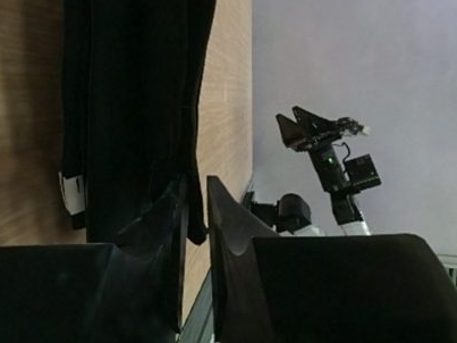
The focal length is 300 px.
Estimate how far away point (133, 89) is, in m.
0.147
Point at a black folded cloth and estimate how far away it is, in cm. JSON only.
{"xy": [126, 145], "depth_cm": 14.9}
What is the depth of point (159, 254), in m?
0.070
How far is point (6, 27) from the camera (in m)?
0.125
